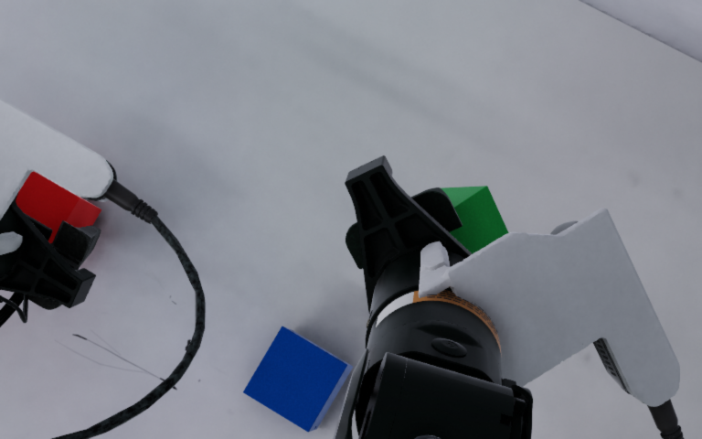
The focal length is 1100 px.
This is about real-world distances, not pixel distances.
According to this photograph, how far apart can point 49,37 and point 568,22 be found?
0.372 meters

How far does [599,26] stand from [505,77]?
7.4 cm

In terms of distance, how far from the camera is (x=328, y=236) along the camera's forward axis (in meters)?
0.758

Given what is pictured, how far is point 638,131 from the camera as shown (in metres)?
0.753

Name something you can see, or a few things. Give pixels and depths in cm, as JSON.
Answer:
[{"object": "blue cube", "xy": [297, 361], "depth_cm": 69.5}]

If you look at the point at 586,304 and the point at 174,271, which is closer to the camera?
the point at 586,304

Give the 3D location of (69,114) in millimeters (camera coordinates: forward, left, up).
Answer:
(786, 202, 75)

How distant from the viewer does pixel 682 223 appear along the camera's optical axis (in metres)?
0.741

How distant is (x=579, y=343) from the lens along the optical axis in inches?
18.71

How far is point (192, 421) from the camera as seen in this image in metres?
0.746

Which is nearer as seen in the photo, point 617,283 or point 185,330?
point 617,283

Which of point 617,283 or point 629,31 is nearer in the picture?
point 617,283

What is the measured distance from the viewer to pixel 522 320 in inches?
18.39

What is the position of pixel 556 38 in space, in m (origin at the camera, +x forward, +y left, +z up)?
(0.767, -0.144, 0.126)

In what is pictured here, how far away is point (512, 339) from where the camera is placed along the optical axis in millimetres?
467

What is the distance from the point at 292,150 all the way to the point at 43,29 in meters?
0.205

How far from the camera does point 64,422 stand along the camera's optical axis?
2.469 feet

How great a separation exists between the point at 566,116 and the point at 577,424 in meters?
0.210
